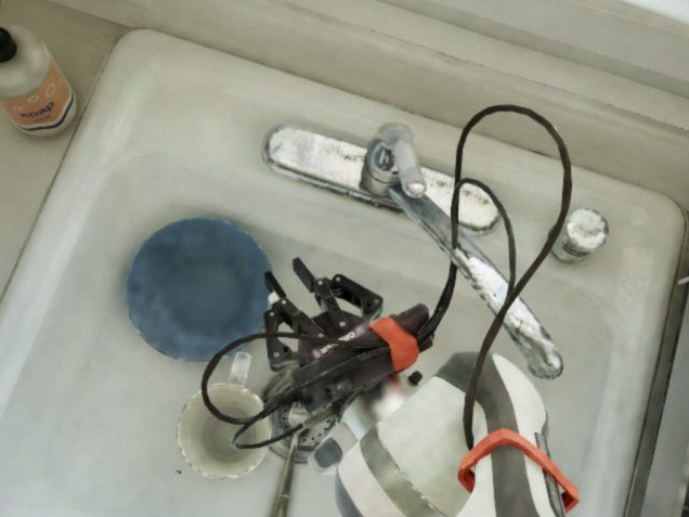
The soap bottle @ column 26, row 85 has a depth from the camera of 0.698 m.
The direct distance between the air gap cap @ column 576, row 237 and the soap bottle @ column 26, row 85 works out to 0.527 m.
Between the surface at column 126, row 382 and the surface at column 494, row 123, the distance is 0.518 m.
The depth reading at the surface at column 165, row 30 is 0.839 m.
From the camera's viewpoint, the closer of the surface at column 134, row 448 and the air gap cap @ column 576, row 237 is the air gap cap @ column 576, row 237.
